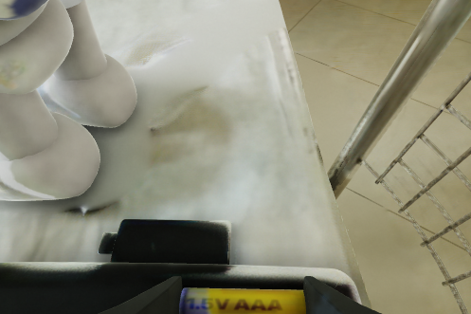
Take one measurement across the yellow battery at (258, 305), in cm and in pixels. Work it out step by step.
Actual span ≈ 4.2 cm
Edge pixels: (179, 304), (306, 306)
Span in the image = √((306 - 179)² + (306 - 304)²) = 127 px
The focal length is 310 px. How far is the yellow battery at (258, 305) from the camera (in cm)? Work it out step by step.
Distance = focal length · actual span / span in the image = 310 · 4.2 / 127 = 10.3 cm
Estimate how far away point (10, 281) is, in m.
0.117
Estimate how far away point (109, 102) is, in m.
0.173
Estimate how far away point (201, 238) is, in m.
0.144
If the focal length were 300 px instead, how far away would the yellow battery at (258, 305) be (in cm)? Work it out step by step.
Distance = focal length · actual span / span in the image = 300 · 4.2 / 127 = 9.9 cm
